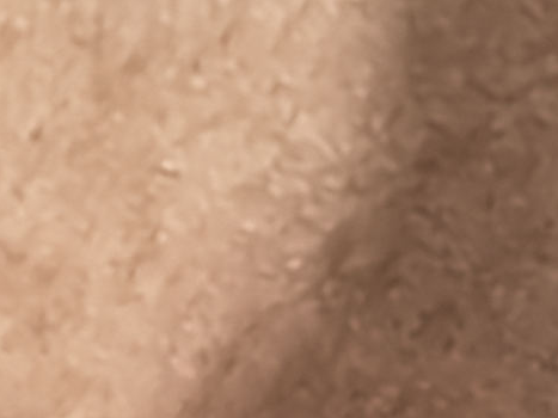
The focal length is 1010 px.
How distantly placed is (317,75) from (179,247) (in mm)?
41

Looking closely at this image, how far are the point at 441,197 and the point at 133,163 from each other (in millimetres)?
57

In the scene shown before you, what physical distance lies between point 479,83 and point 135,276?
0.241ft

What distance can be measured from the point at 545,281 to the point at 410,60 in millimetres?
50

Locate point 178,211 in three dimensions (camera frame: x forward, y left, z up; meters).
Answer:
(0.189, 0.019, -0.001)

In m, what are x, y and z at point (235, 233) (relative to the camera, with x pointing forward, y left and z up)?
(0.190, 0.008, -0.005)

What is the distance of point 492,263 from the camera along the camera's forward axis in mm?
191

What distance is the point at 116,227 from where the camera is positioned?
190 mm

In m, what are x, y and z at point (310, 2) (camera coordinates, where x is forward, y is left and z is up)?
(0.180, -0.006, 0.036)

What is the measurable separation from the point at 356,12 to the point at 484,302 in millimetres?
60

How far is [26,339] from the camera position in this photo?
195 mm

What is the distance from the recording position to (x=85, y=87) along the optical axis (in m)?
0.18

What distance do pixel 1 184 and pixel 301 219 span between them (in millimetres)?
55

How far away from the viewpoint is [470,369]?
19.6cm

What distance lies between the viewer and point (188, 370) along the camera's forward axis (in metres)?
0.20

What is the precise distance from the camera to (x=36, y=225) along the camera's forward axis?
0.623ft

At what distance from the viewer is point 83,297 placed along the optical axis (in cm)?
19.3

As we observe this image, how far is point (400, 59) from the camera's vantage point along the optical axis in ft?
0.60
